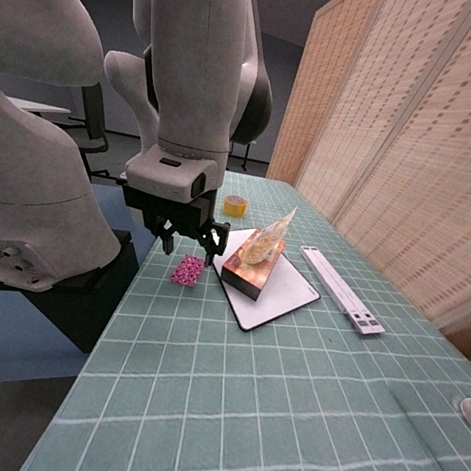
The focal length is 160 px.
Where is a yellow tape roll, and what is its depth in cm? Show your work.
Pixel: (239, 204)
Edge pixels: (223, 203), (245, 209)
Size in pixels = sqrt((245 - 223)**2 + (209 - 203)**2) = 23 px
Physical size ~ 8.9 cm
Depth = focal length * physical size / size in pixels = 160 * 8.9 / 23 = 61.9 cm
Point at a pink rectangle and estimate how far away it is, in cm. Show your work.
Pixel: (193, 265)
Edge pixels: (178, 265), (199, 275)
Size in pixels = sqrt((199 - 178)**2 + (275 - 265)**2) = 23 px
Physical size ~ 5.7 cm
Depth = focal length * physical size / size in pixels = 160 * 5.7 / 23 = 39.7 cm
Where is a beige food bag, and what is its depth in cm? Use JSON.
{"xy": [260, 249], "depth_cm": 32.7}
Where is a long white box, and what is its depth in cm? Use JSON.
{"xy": [316, 263], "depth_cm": 46.3}
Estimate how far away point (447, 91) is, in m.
0.425
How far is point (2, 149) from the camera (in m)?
0.175
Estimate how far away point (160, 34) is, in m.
0.125
